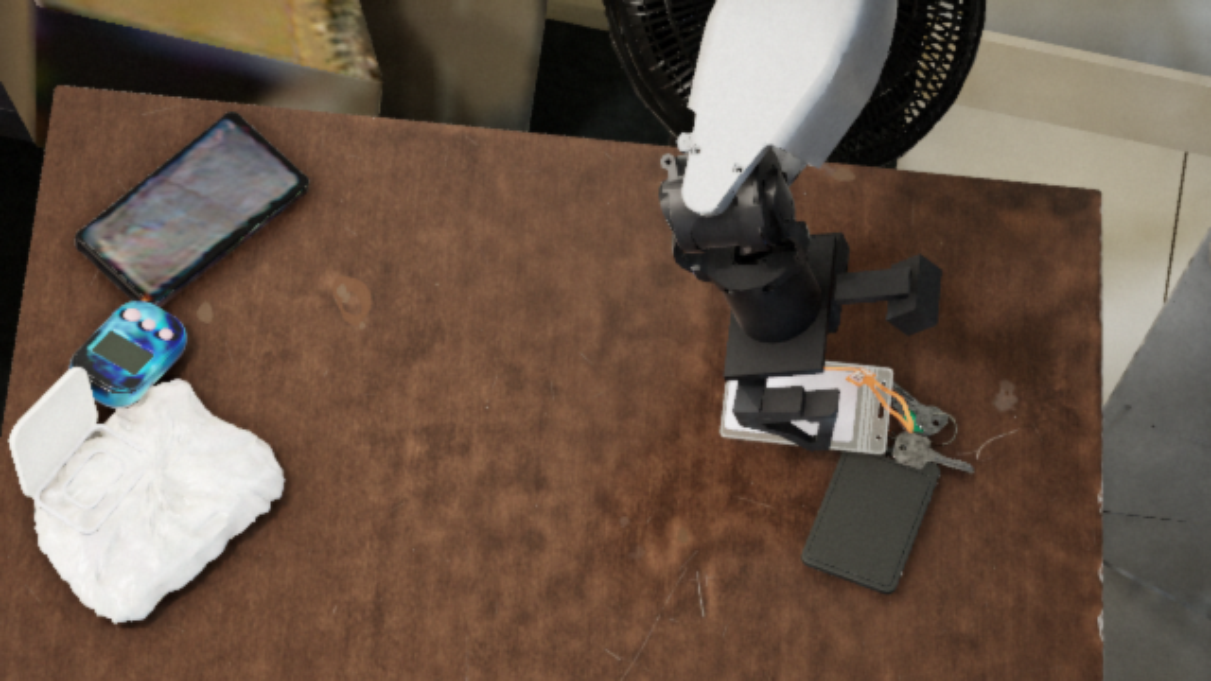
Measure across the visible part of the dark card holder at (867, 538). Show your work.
Physical span ≈ 6.6 cm
Edges: (830, 480), (917, 532)
Span in pixels = √((917 - 830)² + (532 - 480)²) = 101 px
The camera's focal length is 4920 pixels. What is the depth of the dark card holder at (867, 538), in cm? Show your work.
Depth = focal length × physical span / span in pixels = 4920 × 6.6 / 101 = 321.5 cm
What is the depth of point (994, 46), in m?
4.216
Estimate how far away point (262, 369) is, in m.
3.215
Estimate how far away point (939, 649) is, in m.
3.153
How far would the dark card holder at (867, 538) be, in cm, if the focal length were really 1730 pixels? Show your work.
Depth = focal length × physical span / span in pixels = 1730 × 6.6 / 101 = 113.0 cm
